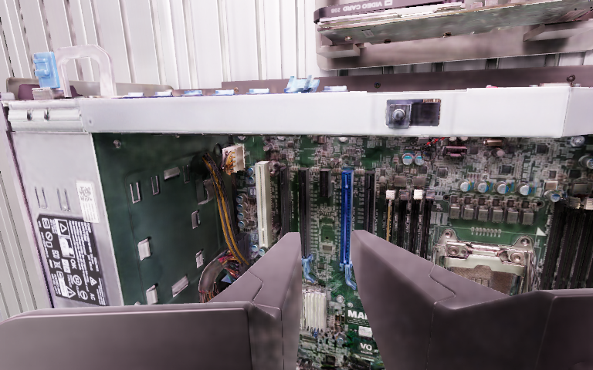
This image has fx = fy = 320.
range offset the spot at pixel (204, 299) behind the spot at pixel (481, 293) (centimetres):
22
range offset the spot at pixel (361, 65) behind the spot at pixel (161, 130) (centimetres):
12
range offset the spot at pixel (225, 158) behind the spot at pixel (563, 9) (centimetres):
11
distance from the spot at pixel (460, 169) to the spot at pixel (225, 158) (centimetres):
20
